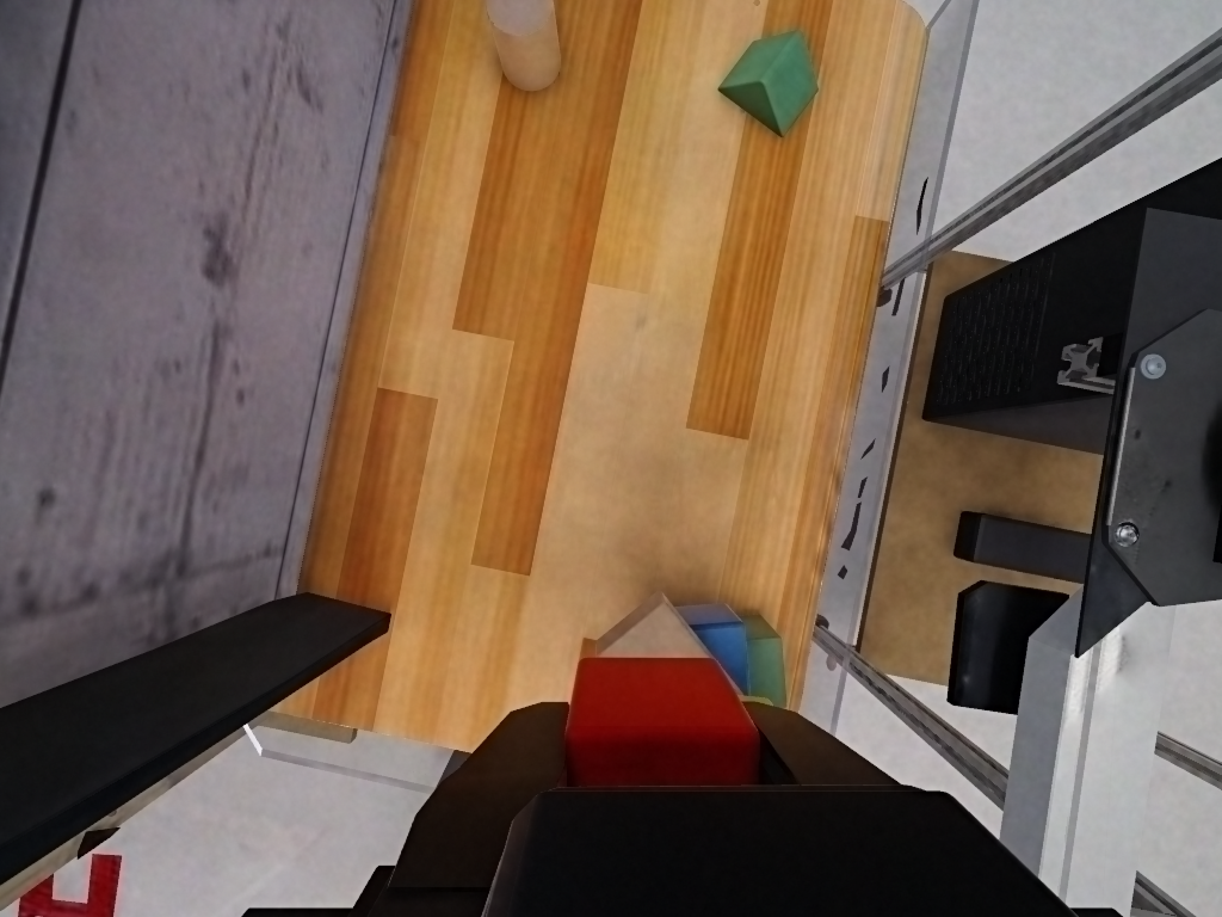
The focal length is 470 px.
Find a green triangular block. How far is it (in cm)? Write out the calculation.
Location: (772, 66)
Edge pixels: (745, 50), (811, 99)
Size in pixels = √((811 − 745)² + (99 − 50)²) = 82 px
True size ≈ 3.9 cm
Distance = focal length × true size / size in pixels = 470 × 3.9 / 82 = 22.4 cm
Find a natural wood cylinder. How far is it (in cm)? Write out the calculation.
Location: (517, 42)
Edge pixels: (496, 47), (558, 39)
Size in pixels = √((558 − 496)² + (47 − 39)²) = 63 px
True size ≈ 2.8 cm
Distance = focal length × true size / size in pixels = 470 × 2.8 / 63 = 20.9 cm
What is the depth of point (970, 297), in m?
0.534
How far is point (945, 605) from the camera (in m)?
0.586
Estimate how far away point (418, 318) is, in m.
0.225
